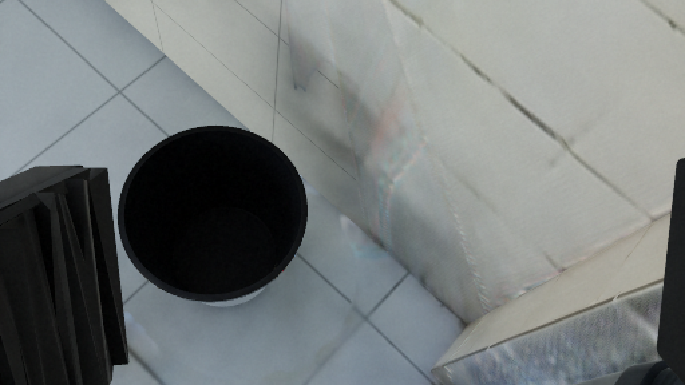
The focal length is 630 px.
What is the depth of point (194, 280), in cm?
128.6
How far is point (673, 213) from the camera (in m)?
0.078
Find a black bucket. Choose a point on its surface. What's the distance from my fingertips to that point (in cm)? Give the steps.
Where the fingertips would meet: at (385, 263), depth: about 8.3 cm
Black bucket: at (181, 227), depth: about 131.3 cm
Ahead = object depth - fingertip depth = 131.3 - 8.3 = 123.0 cm
Right of the fingertips: about -34.3 cm
Down from the fingertips: about 6.5 cm
Total distance = sqrt(ahead^2 + right^2 + down^2) = sqrt(123.0^2 + (-34.3)^2 + 6.5^2) = 127.9 cm
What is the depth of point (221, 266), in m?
1.302
